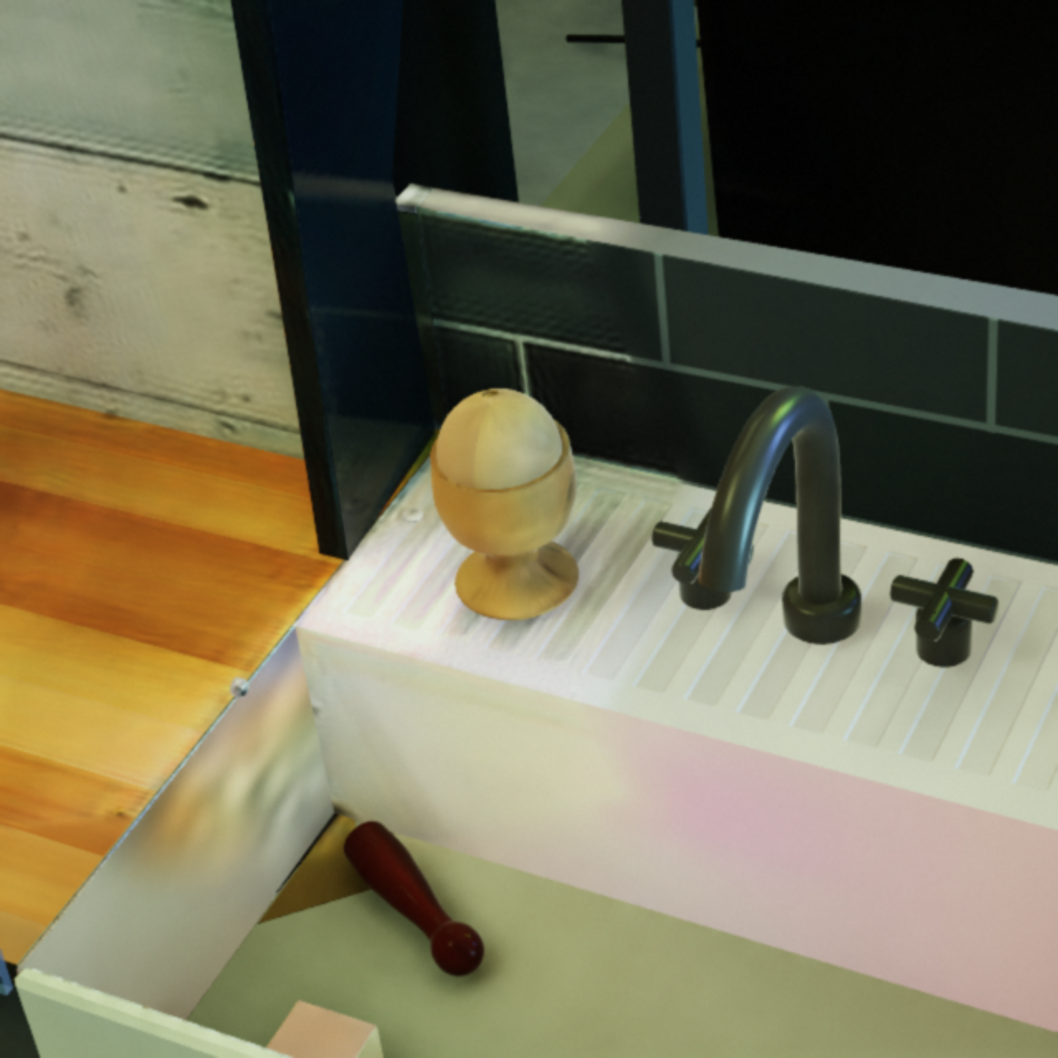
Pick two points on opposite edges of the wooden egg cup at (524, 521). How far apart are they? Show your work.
Physical size ≈ 4.0 cm
Opposite edges: (449, 533), (570, 515)
Size in pixels = √((570 - 449)² + (533 - 515)²) = 122 px
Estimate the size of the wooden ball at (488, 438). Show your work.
Physical size ≈ 4.0 cm
Opposite edges: (438, 438), (560, 438)
Size in pixels = 560 - 438 = 122 px
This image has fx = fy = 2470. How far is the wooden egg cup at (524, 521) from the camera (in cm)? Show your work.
Depth = focal length · physical size / size in pixels = 2470 · 4.0 / 122 = 81.0 cm
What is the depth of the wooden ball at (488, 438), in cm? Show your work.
Depth = focal length · physical size / size in pixels = 2470 · 4.0 / 122 = 81.0 cm
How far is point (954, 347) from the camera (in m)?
0.797
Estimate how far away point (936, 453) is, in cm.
82.7
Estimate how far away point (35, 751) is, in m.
0.811
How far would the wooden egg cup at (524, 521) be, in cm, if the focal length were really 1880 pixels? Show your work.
Depth = focal length · physical size / size in pixels = 1880 · 4.0 / 122 = 61.6 cm
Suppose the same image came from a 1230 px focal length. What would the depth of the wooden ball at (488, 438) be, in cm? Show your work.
Depth = focal length · physical size / size in pixels = 1230 · 4.0 / 122 = 40.3 cm
